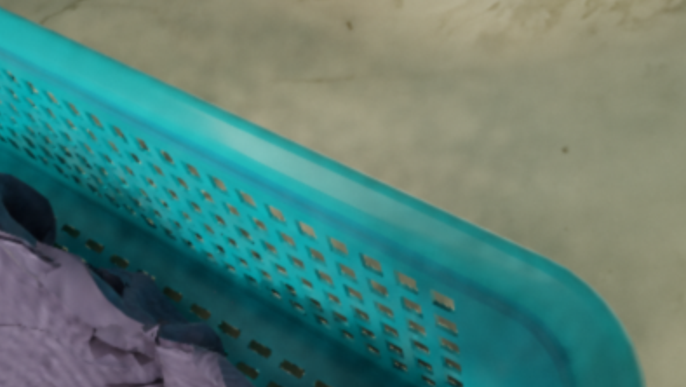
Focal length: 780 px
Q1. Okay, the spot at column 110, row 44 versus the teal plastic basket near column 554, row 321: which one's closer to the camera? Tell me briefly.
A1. Looks like the teal plastic basket near column 554, row 321.

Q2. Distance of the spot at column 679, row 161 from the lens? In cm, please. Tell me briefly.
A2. Around 27.8 centimeters.

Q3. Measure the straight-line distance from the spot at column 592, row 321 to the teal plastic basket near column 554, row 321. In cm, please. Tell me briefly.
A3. Approximately 0.8 centimeters.

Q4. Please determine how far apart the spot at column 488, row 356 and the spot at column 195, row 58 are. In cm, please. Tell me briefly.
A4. Approximately 21.6 centimeters.

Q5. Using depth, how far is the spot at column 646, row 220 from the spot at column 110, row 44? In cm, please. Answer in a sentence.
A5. The distance is about 25.7 centimeters.

